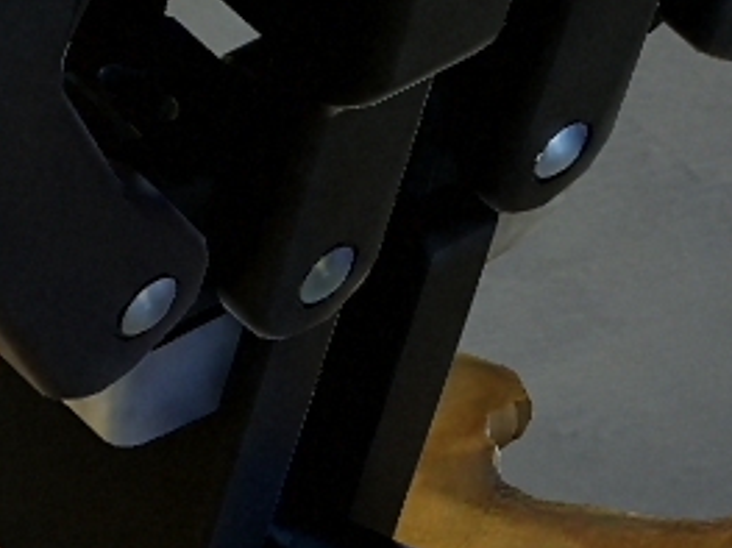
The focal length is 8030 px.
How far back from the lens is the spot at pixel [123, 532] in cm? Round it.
Depth: 55 cm.

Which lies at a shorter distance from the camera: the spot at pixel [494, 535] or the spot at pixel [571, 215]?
the spot at pixel [494, 535]

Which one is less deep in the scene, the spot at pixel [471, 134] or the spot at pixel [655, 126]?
The spot at pixel [471, 134] is nearer.

